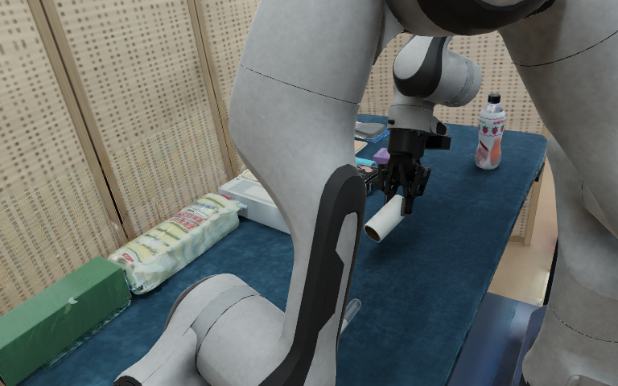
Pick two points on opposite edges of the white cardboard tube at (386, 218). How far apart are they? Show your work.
True size ≈ 9.3 cm
Endpoints: (369, 236), (401, 204)
Size in pixels = √((401 - 369)² + (236 - 204)²) = 45 px
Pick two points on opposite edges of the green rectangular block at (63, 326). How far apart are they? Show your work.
True size ≈ 12.5 cm
Endpoints: (41, 291), (77, 347)
Size in pixels = √((77 - 41)² + (347 - 291)²) = 67 px
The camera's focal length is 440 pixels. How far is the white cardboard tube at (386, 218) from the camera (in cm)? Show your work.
Distance = focal length × true size / size in pixels = 440 × 9.3 / 45 = 90.9 cm
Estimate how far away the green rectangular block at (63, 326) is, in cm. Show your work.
Distance = focal length × true size / size in pixels = 440 × 12.5 / 67 = 82.1 cm
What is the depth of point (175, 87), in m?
1.490
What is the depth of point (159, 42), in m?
1.406
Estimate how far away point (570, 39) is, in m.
0.369
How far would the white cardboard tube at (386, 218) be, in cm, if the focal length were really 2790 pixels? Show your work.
Distance = focal length × true size / size in pixels = 2790 × 9.3 / 45 = 576.6 cm
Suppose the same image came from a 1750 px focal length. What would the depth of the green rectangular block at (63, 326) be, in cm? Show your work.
Distance = focal length × true size / size in pixels = 1750 × 12.5 / 67 = 326.5 cm
